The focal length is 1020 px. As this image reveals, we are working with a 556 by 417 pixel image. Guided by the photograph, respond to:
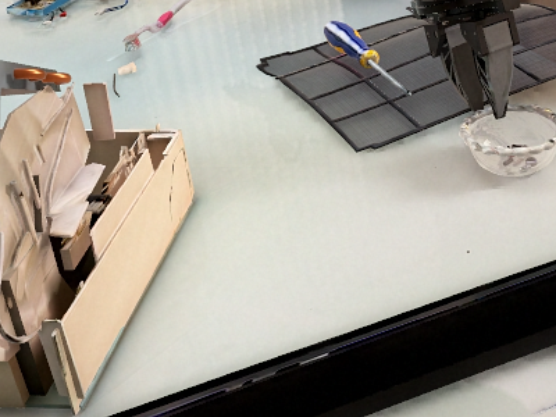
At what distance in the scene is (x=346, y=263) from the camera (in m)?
0.80

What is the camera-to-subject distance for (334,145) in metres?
0.97

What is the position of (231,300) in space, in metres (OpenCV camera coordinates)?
(-0.036, 0.071, 0.781)

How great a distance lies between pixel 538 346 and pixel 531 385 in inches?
1.18

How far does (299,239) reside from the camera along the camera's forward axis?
2.753 feet

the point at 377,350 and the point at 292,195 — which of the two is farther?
the point at 292,195

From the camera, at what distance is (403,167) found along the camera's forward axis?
91.3 cm

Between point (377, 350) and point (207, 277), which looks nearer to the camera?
point (377, 350)

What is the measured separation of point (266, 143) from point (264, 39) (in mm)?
270

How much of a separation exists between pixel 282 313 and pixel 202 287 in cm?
7.9

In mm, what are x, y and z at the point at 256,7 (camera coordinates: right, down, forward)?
(-28, -262, 1322)

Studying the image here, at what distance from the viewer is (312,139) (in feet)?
3.23

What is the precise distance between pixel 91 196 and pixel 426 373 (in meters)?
0.29

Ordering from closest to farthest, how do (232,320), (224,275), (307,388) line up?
1. (307,388)
2. (232,320)
3. (224,275)

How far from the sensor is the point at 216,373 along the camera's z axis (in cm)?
71.2

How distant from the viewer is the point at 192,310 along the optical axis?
779mm

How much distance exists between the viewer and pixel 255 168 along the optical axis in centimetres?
95.3
